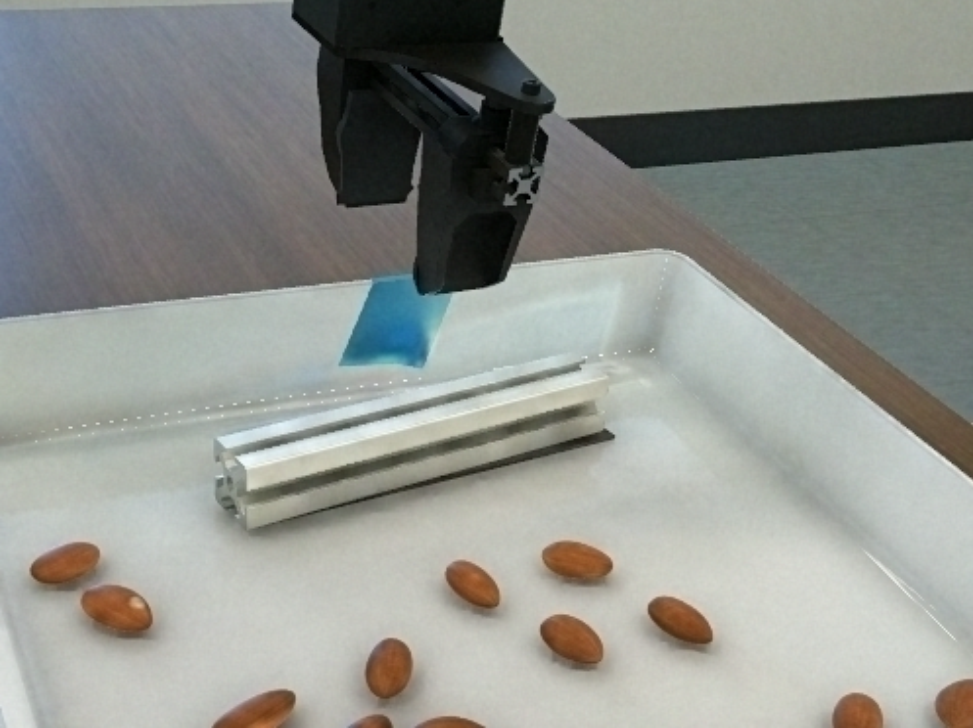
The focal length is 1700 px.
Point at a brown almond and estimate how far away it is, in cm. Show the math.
Position in the image: (560, 558)
Edges: (542, 559), (612, 559)
Size in pixels = 612 - 542 = 70 px
Actual size ~ 1.9 cm
Depth = focal length * actual size / size in pixels = 1700 * 1.9 / 70 = 46.1 cm
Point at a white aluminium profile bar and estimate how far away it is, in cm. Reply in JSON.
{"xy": [275, 492], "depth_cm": 46.5}
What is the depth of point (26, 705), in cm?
37.6
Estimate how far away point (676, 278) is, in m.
0.584
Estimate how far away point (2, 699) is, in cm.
34.5
